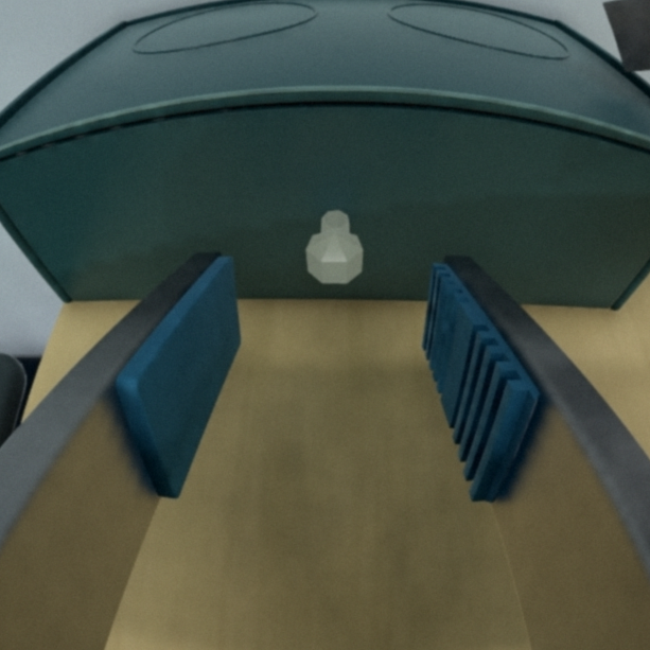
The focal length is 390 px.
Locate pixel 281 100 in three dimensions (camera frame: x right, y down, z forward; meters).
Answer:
(-0.010, -0.051, 0.078)

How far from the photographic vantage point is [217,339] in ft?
0.234

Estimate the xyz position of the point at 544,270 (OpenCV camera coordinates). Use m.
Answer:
(0.077, -0.019, 0.121)

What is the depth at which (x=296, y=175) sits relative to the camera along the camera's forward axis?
0.096 m

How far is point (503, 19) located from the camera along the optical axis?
0.432 feet

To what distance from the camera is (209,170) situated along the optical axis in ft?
0.309

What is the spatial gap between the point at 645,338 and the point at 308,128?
158 millimetres

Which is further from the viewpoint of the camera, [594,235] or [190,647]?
[594,235]

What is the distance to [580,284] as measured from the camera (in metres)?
0.125

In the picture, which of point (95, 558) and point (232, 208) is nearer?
point (95, 558)

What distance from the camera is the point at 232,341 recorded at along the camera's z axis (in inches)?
3.24

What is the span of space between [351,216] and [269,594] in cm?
10.9

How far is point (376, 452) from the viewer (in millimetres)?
112

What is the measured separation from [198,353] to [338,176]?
60 millimetres

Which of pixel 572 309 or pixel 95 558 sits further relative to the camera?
pixel 572 309

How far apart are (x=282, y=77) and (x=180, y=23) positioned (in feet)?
0.358

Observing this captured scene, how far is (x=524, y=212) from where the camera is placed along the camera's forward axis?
101 mm
